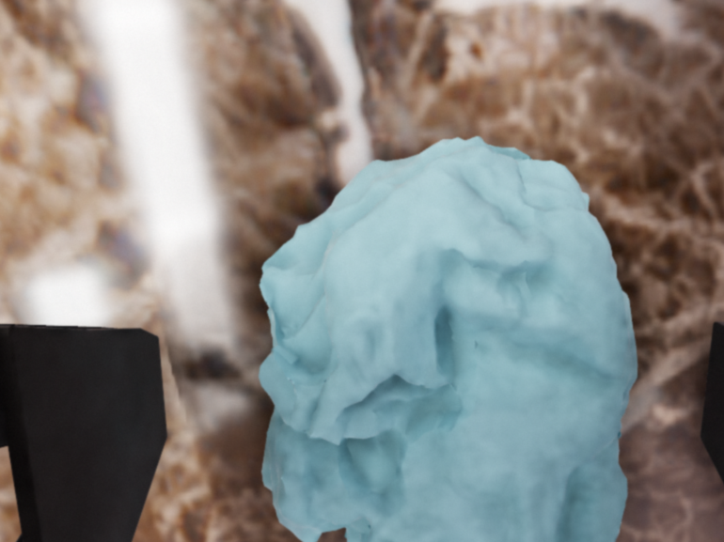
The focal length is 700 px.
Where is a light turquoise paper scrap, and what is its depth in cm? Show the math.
Location: (460, 382)
Edges: (258, 377), (637, 377)
Span in the image = 637 - 258 = 379 px
Actual span: about 4.2 cm
Distance = focal length * actual span / span in the image = 700 * 4.2 / 379 = 7.8 cm
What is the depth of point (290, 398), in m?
0.078
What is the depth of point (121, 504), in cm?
7.8
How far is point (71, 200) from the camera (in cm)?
9.3
